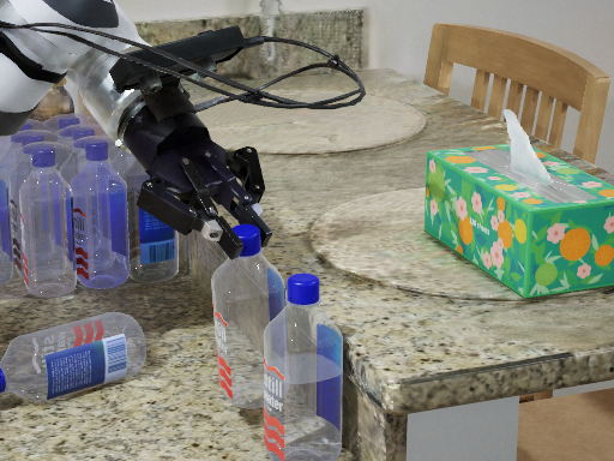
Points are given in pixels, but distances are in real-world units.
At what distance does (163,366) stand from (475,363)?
1.353 ft

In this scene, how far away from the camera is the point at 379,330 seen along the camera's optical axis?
1.341 m

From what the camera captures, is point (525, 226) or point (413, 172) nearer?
point (525, 226)

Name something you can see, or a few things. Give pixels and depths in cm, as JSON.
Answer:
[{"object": "placemat", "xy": [378, 234], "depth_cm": 158.8}, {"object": "water bottle", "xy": [61, 367], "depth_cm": 144.9}, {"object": "wooden chair", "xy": [530, 55], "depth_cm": 217.2}, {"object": "white tissue", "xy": [521, 149], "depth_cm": 149.1}]

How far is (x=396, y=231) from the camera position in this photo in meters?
1.600

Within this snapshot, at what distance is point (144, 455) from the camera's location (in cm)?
135.3

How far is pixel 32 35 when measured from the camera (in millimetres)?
1324

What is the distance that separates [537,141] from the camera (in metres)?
2.000

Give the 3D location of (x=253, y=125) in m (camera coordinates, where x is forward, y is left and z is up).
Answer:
(2.051, 0.076, 0.149)

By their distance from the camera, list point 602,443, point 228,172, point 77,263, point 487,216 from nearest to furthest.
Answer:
point 228,172 → point 487,216 → point 77,263 → point 602,443

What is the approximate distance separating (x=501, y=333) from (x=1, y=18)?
545mm

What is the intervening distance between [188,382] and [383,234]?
0.270 metres

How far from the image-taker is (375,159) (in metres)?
1.909

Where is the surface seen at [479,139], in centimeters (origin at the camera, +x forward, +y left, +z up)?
(200.6, -23.9, 12.6)

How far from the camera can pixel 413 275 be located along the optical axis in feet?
4.804

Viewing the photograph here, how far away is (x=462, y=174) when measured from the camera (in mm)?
1496

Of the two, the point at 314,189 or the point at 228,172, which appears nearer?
the point at 228,172

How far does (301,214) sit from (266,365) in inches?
15.71
